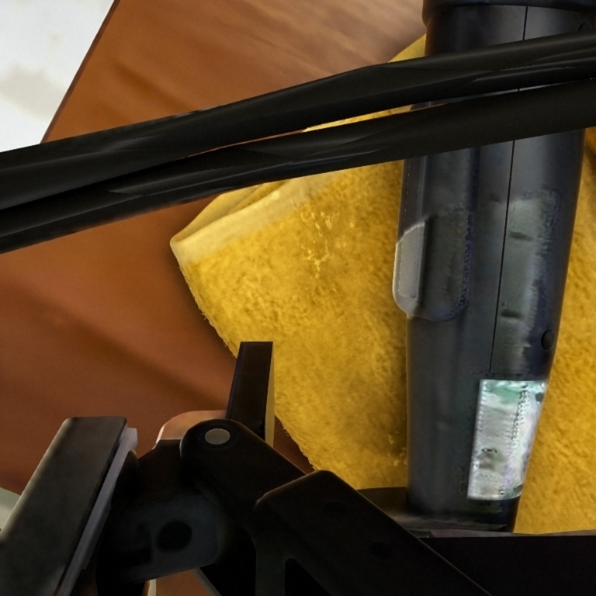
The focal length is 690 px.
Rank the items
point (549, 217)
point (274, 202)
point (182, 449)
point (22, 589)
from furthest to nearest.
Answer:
1. point (274, 202)
2. point (549, 217)
3. point (182, 449)
4. point (22, 589)

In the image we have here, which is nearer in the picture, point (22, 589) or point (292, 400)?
point (22, 589)

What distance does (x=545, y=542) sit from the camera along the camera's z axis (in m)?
0.092

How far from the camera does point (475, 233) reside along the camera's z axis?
19.3 cm

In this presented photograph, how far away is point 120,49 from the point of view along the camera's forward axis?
9.77 inches

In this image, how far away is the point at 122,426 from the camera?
106mm

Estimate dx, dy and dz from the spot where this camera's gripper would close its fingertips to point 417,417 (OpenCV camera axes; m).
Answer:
(0.003, 0.022, 0.043)

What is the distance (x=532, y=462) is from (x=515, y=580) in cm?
17.2

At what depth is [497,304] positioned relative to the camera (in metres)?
0.195

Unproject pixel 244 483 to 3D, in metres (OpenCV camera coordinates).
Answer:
(-0.008, 0.027, 0.100)

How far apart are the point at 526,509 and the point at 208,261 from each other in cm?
14.3

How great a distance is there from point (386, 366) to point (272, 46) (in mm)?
121

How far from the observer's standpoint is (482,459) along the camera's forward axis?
0.204 m

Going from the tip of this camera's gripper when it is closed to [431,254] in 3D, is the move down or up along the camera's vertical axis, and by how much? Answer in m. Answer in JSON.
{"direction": "up", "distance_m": 0.027}

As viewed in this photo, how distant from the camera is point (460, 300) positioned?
0.194m

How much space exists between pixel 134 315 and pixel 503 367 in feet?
0.447

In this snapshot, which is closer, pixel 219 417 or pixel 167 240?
pixel 219 417

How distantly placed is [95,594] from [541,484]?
19.4cm

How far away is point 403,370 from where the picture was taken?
0.238 meters

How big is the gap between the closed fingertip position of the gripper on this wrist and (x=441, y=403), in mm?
40

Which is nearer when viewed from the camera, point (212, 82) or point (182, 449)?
point (182, 449)

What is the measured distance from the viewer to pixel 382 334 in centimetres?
23.6

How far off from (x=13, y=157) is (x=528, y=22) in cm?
16.9

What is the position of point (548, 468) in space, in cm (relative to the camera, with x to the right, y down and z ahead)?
(8.9, 6.1, 24.5)

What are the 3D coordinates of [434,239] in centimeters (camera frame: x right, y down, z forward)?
(3.8, -1.6, 19.3)

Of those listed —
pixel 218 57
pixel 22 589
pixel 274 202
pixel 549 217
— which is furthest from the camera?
pixel 218 57

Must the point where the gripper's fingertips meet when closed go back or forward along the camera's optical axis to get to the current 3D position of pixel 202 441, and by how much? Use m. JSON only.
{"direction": "back", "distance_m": 0.057}
